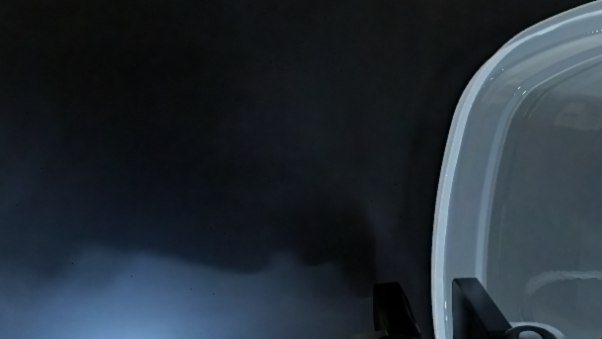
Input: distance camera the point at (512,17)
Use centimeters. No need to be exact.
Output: Roughly 19cm.
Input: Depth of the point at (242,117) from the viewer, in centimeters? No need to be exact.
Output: Its depth is about 16cm.
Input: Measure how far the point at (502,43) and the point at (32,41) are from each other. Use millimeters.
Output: roughly 137mm
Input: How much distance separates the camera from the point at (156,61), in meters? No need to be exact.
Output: The camera is 0.15m from the point at (156,61).
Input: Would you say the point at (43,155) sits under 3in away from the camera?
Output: no
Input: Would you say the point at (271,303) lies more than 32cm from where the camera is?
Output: no
